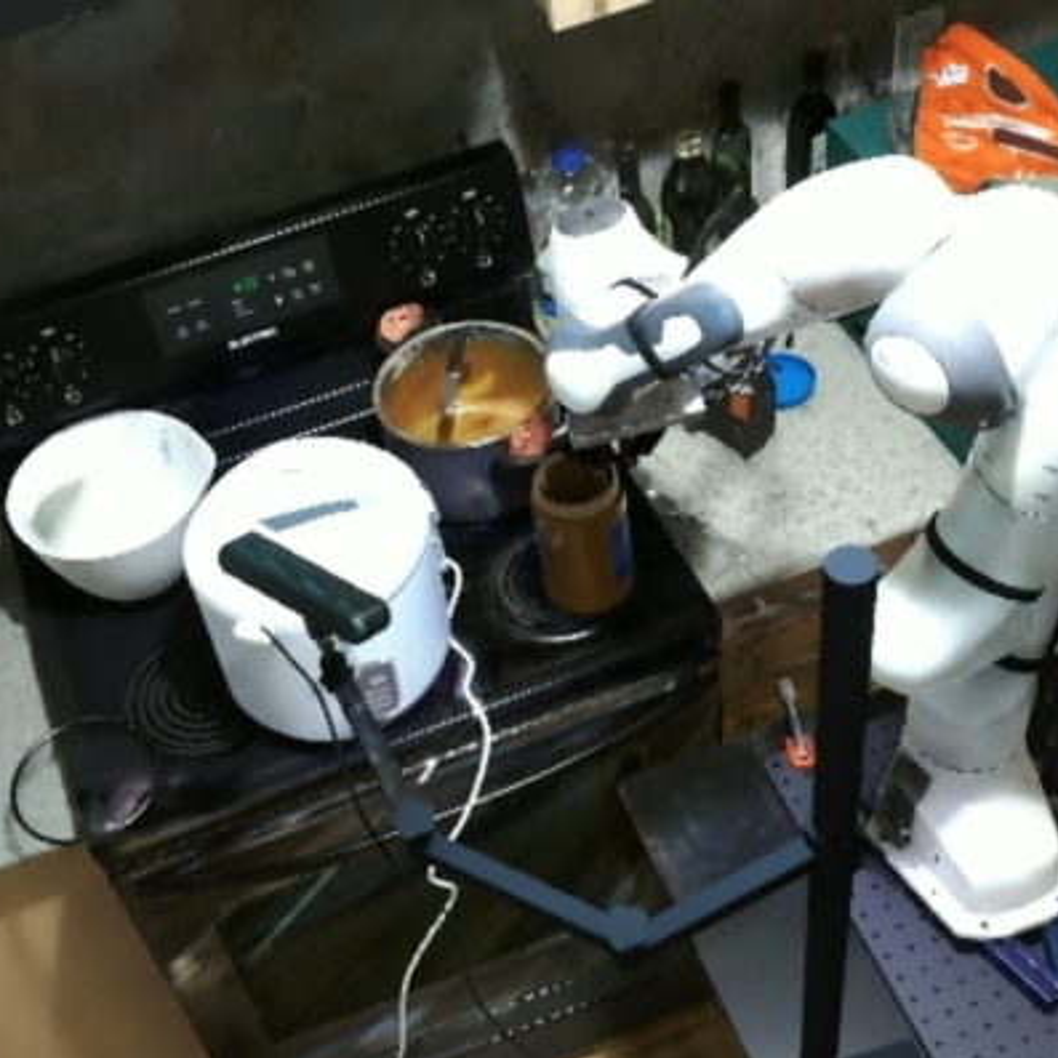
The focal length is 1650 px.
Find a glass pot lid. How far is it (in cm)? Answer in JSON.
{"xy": [86, 782], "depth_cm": 184.0}
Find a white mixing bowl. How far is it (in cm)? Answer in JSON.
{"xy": [139, 462], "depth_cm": 209.3}
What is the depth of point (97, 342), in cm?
201.7
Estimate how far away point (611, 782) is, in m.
2.028
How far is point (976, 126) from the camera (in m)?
1.911
